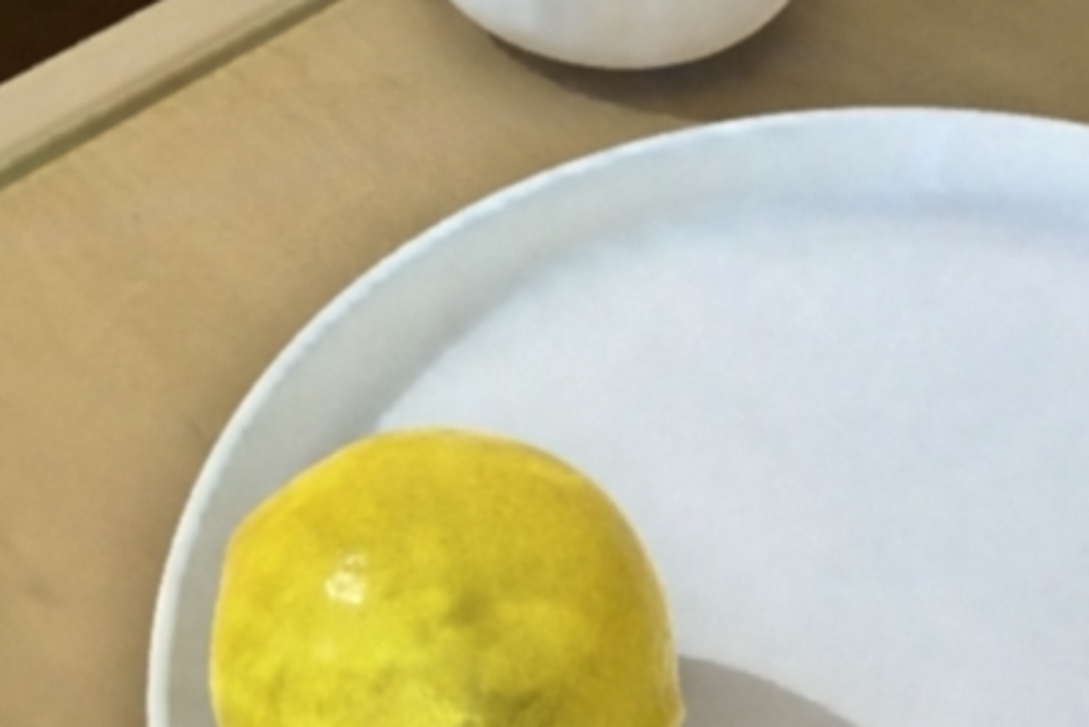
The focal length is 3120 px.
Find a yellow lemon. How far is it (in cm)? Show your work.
Position in the image: (418, 599)
Opposite edges: (212, 690), (671, 624)
Apparent size = √((671 - 212)² + (690 - 624)²) = 464 px
True size ≈ 6.6 cm
Depth = focal length × true size / apparent size = 3120 × 6.6 / 464 = 44.4 cm
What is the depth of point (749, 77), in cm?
61.7
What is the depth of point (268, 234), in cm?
57.8
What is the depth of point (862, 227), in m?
0.580
